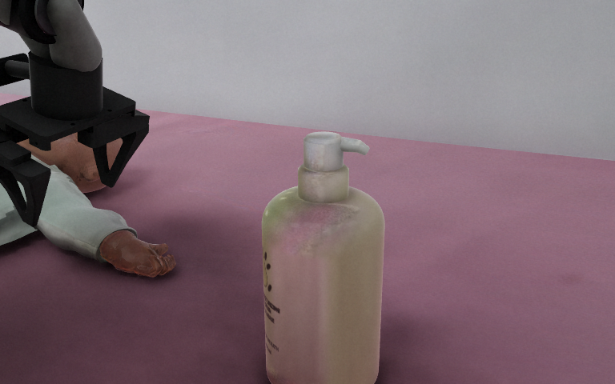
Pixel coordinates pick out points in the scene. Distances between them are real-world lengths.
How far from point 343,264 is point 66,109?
27.6 cm

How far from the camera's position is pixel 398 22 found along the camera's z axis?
100.3 cm

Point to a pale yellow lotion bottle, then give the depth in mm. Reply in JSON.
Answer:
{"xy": [323, 275], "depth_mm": 371}

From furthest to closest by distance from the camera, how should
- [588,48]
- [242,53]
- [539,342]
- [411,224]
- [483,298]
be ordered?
[242,53] > [588,48] > [411,224] > [483,298] > [539,342]

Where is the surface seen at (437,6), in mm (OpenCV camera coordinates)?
(205, -292, 968)

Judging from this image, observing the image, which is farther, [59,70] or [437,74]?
[437,74]

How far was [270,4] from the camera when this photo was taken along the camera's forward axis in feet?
3.583

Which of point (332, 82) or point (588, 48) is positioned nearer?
point (588, 48)

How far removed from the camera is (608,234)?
672 mm

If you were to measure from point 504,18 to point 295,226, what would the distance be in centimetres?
70.0

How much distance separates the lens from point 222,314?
0.517 m

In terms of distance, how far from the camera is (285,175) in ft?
2.828

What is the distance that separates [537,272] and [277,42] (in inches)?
26.97

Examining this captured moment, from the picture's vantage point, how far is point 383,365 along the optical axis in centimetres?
45.0

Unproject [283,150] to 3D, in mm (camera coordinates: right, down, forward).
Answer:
(-38, -66, 979)

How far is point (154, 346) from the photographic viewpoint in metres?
0.474

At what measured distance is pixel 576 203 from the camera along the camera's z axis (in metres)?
0.758

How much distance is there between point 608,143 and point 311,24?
518 mm
